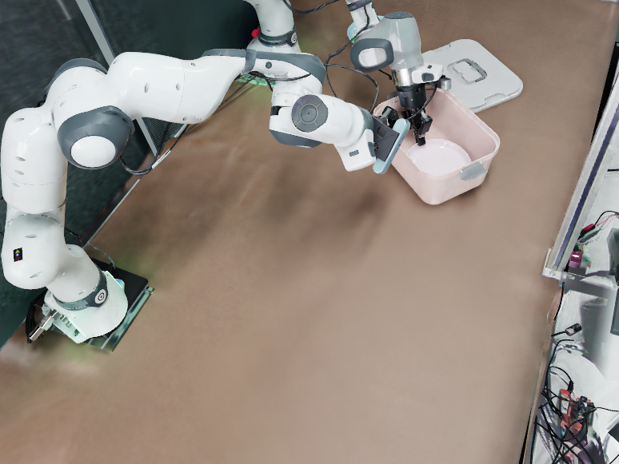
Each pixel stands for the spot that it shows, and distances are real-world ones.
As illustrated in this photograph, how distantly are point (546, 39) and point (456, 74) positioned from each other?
0.35m

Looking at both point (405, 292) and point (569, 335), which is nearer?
point (569, 335)

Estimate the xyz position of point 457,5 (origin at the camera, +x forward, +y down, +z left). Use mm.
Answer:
(2027, -827, -539)

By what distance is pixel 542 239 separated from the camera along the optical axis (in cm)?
138.1

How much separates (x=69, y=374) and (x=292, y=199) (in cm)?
72.2

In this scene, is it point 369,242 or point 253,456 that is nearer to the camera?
point 253,456

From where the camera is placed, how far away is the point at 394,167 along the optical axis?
61.85 inches

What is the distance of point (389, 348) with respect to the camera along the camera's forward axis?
1.26 metres

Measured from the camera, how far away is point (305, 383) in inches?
48.46

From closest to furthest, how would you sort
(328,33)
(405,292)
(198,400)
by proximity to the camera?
(198,400)
(405,292)
(328,33)

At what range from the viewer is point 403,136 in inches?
44.04

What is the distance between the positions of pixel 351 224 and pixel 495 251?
1.203 feet

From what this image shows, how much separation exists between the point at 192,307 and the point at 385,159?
24.34 inches

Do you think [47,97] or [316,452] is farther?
[316,452]

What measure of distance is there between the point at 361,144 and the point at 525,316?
1.811 feet

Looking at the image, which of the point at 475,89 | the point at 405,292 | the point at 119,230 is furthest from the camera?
the point at 475,89

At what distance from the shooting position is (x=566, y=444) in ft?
3.58

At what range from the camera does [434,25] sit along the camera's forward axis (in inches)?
77.69

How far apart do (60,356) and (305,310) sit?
612 mm

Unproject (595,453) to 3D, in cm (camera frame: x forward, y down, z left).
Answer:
(107.9, 42.1, -54.3)

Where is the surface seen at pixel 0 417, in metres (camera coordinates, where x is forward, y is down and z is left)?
(1.268, 0.429, 0.714)

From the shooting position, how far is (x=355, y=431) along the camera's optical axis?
1157mm

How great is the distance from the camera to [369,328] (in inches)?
50.90
